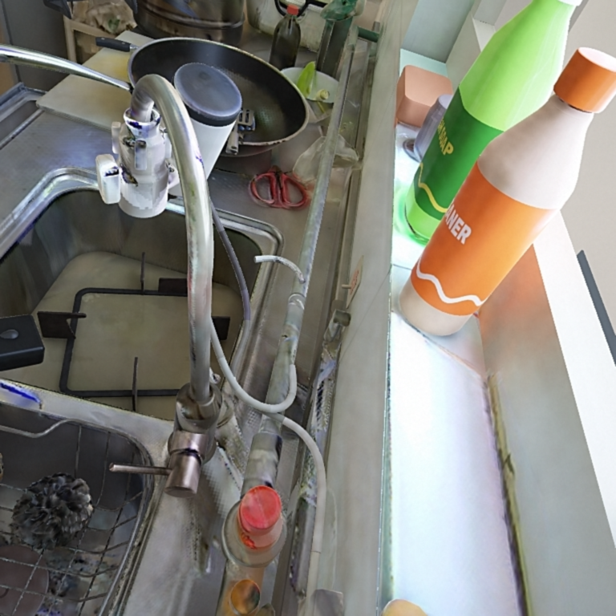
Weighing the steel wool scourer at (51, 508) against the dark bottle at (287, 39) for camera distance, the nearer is the steel wool scourer.
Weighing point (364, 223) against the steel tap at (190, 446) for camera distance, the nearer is the steel tap at (190, 446).
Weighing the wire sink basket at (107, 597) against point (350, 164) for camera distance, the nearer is the wire sink basket at (107, 597).
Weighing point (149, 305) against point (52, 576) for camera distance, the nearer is point (52, 576).
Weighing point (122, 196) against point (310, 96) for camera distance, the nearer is point (122, 196).
